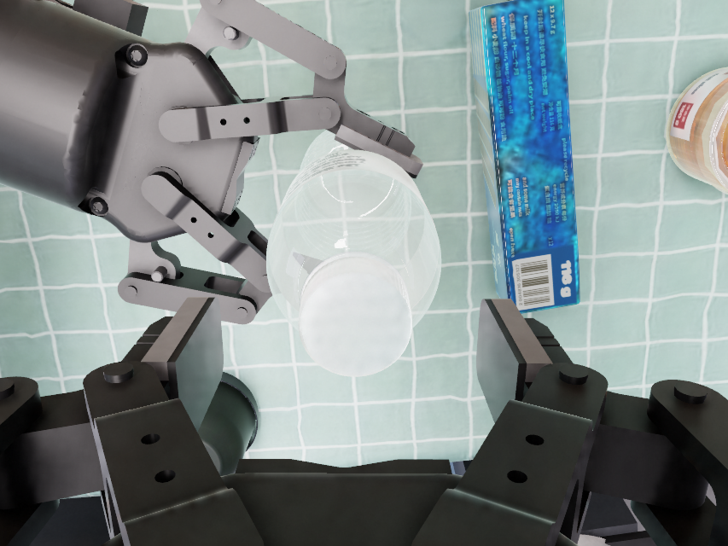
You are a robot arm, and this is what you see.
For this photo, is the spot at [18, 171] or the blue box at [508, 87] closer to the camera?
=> The spot at [18, 171] is the nearer one.
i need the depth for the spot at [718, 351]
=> The spot at [718, 351] sits about 51.1 cm away.
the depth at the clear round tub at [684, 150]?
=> About 42.7 cm from the camera.
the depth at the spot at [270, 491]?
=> I'd say 8.4 cm.
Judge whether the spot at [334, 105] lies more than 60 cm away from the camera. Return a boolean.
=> False
